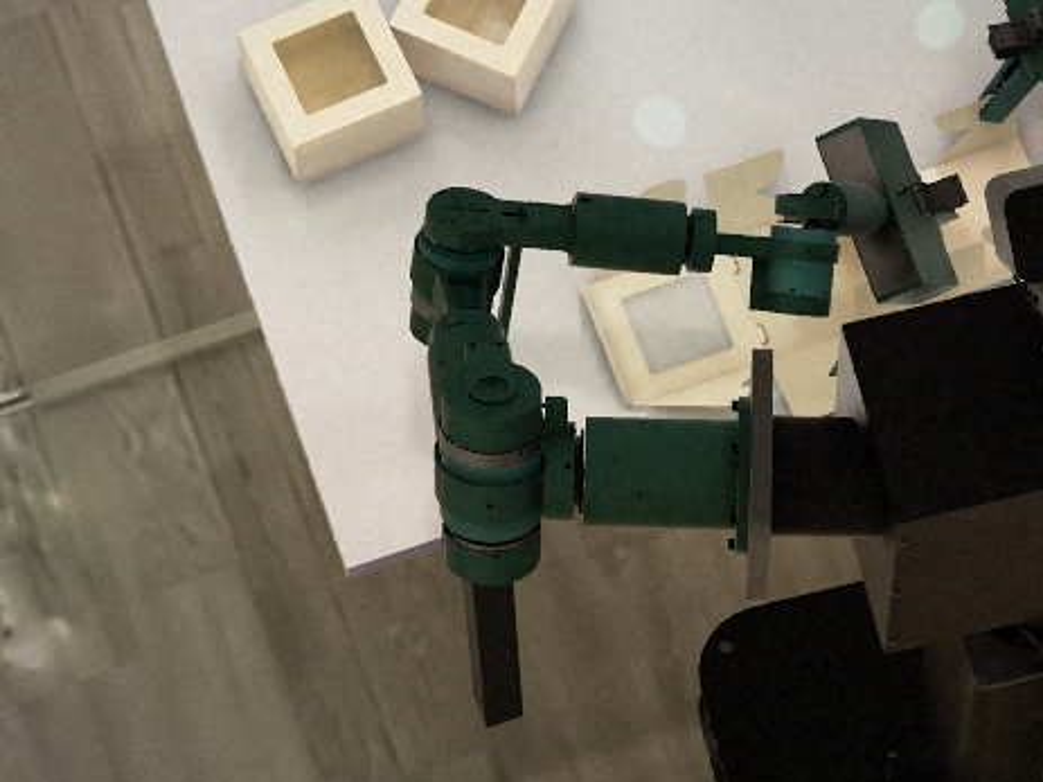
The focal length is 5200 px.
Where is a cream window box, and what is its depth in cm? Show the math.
Location: (361, 73)
Edge pixels: (301, 7), (364, 157)
Span in pixels = sqrt((364 - 301)^2 + (157 - 7)^2) = 163 px
Physical span: about 14.2 cm
Depth = focal length * physical span / span in pixels = 5200 * 14.2 / 163 = 453.0 cm
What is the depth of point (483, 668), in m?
5.038
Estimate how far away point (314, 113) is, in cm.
447.0
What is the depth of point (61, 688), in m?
5.225
